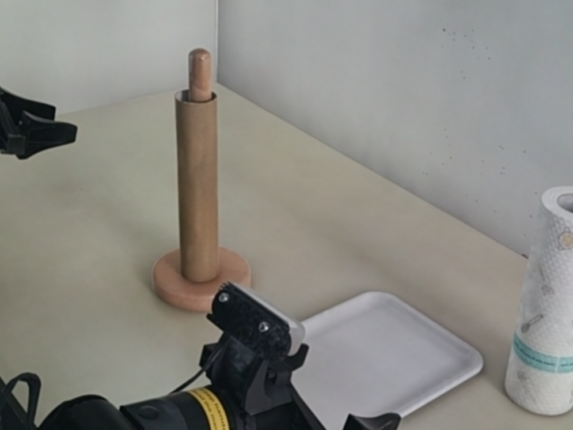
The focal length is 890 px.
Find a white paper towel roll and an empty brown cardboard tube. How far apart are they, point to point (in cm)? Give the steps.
White paper towel roll: at (541, 361), depth: about 95.9 cm
Empty brown cardboard tube: at (198, 143), depth: about 105.3 cm
Offset in the image plane: about 45.1 cm
Depth offset = 105.3 - 95.9 = 9.4 cm
Straight-line distance = sqrt(offset in the image plane^2 + depth offset^2) = sqrt(45.1^2 + 9.4^2) = 46.1 cm
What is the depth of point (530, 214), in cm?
125.9
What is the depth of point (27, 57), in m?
1.562
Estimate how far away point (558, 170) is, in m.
1.200
